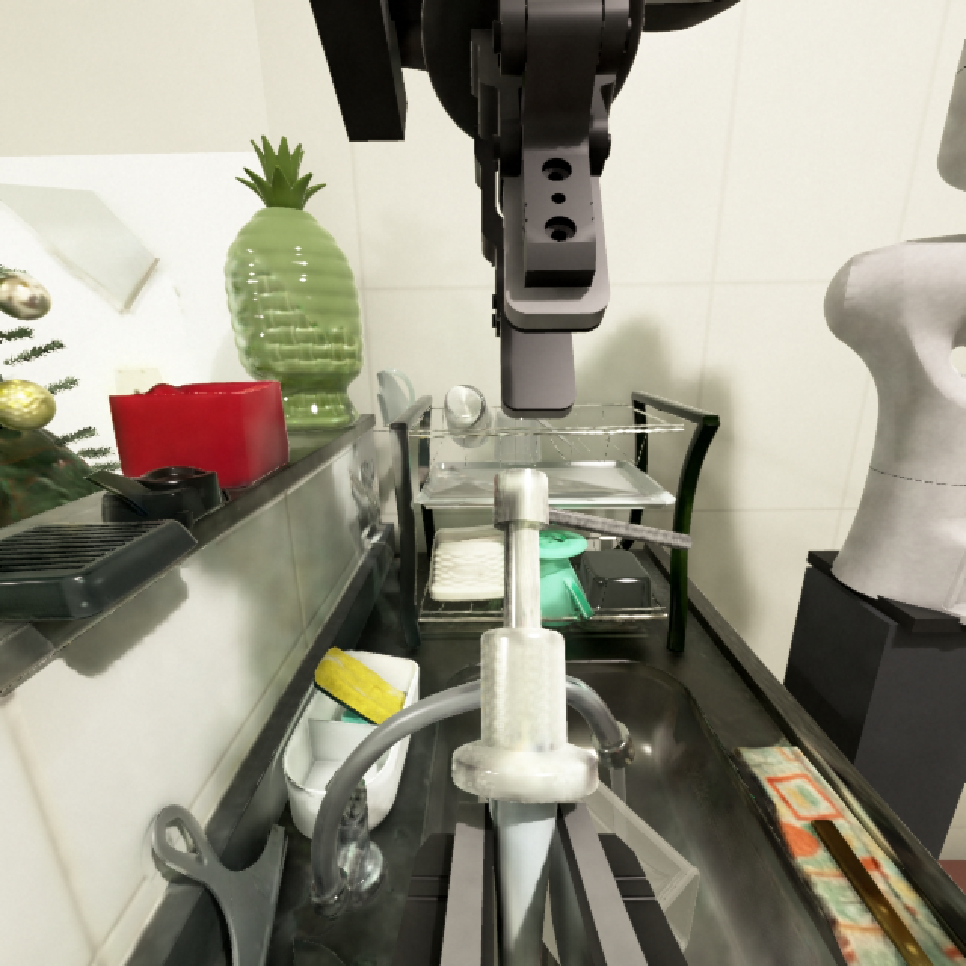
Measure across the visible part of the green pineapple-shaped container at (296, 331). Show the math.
Actual size: about 31.8 cm
Edge pixels: (281, 206), (309, 430)
Size in the image = sqrt((309 - 281)^2 + (430 - 206)^2) = 226 px
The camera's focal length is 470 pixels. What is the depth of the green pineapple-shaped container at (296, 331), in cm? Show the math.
Depth = focal length * actual size / size in the image = 470 * 31.8 / 226 = 66.1 cm
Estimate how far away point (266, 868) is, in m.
0.376
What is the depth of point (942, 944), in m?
0.336
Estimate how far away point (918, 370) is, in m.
0.483
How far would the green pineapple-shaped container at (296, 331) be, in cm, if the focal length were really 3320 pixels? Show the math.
Depth = focal length * actual size / size in the image = 3320 * 31.8 / 226 = 467.2 cm
